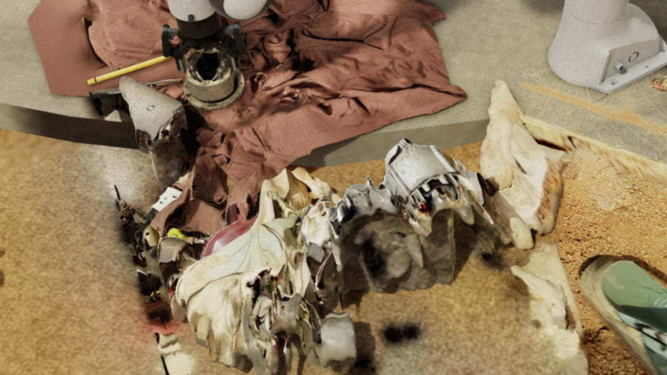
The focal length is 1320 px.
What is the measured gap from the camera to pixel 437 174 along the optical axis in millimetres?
2063

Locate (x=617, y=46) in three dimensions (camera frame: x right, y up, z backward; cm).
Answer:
(50.6, 25.2, -234.5)

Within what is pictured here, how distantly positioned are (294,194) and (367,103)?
0.730 feet

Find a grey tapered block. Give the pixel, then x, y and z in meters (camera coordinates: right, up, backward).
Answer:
(156, 131), at (-0.302, 0.095, -2.238)

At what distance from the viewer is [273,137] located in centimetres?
231.2

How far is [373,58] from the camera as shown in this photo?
7.900 feet

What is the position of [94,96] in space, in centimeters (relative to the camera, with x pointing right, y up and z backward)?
(-43.6, 16.7, -240.1)

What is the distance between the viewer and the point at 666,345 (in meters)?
2.07

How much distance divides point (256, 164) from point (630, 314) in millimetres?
680

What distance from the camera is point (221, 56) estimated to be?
2.34m

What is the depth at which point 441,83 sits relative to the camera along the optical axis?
2395 mm

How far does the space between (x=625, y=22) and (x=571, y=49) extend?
0.346ft

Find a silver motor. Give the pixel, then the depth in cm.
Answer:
(444, 190), 203.9 cm

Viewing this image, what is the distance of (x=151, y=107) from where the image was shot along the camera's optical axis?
2267 mm

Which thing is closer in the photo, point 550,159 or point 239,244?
point 239,244

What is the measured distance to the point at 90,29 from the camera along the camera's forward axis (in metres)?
2.51

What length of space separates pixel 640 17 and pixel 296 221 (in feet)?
2.44

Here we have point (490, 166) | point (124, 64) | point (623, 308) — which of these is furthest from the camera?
point (124, 64)

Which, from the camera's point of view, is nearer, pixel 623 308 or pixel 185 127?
pixel 623 308
